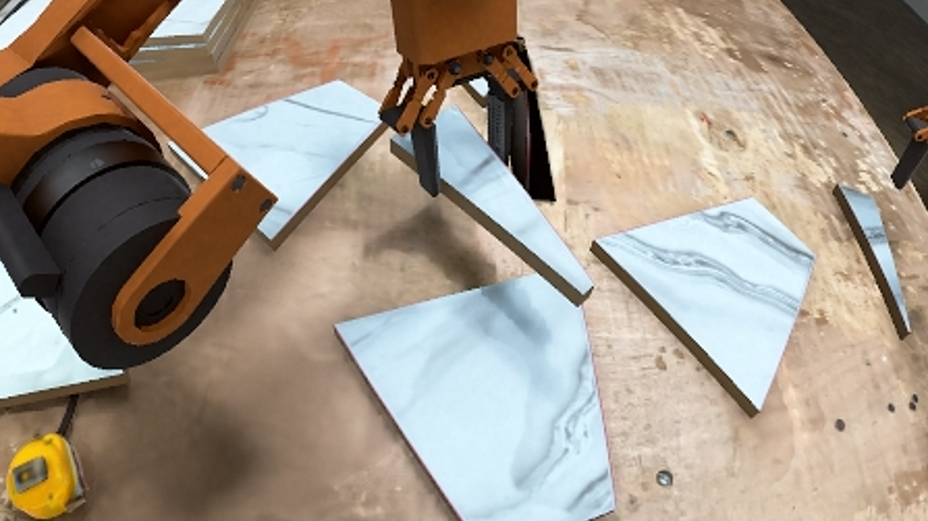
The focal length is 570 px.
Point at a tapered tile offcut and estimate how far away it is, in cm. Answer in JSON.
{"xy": [542, 245], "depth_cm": 39.5}
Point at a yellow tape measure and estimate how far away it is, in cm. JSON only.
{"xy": [59, 476], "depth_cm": 37.1}
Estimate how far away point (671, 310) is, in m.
0.458
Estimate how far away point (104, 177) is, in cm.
14.5
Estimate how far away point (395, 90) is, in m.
0.387
